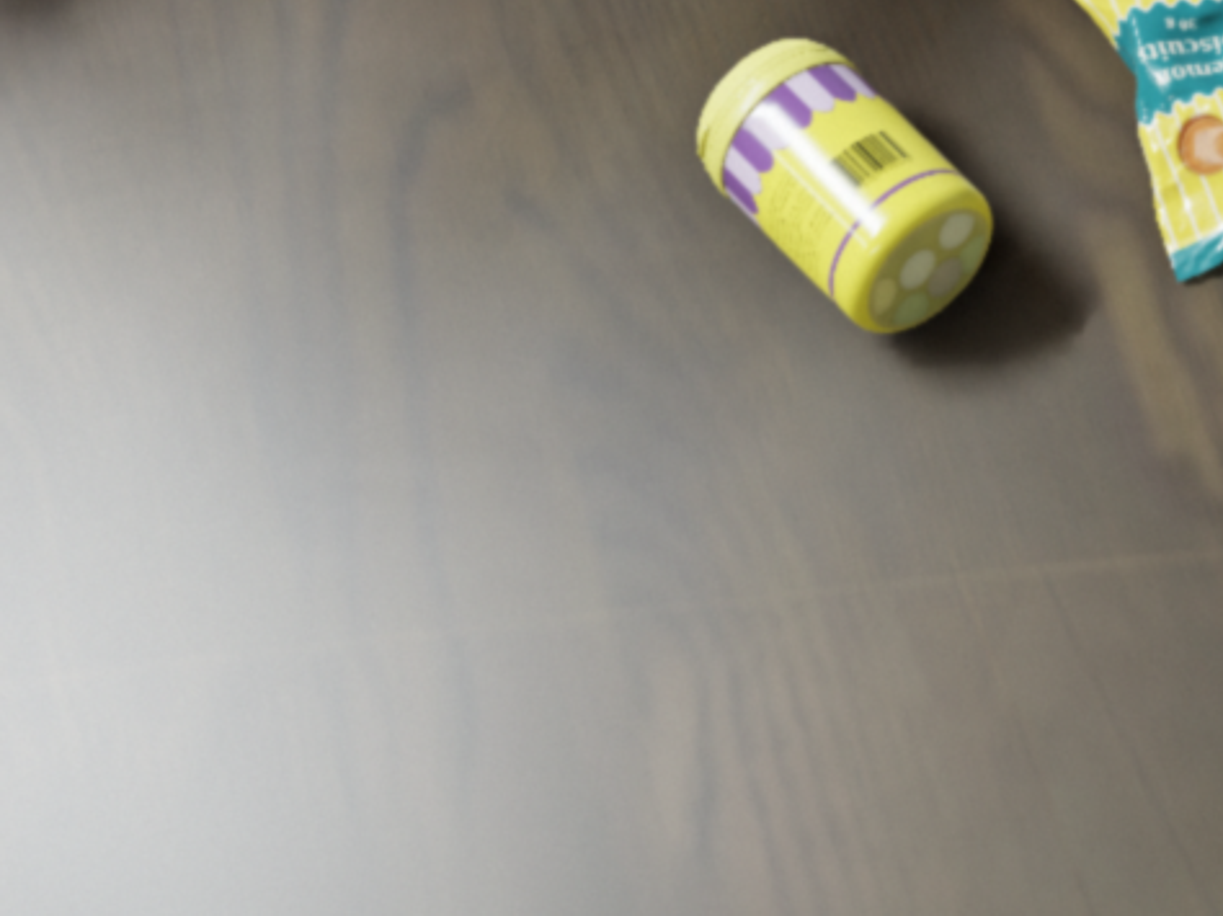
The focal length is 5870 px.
how long is the thing, the yellow cylindrical container at (873, 259)
A. 0.05m B. 0.01m C. 0.10m D. 0.02m
Answer:
C
Jaw opening for the yellow cylindrical container at (873, 259)?
A. 0.06m B. 0.03m
Answer:
A
Give me the range from the camera to the yellow snack packet.
A. 3.02m B. 1.91m
Answer:
B
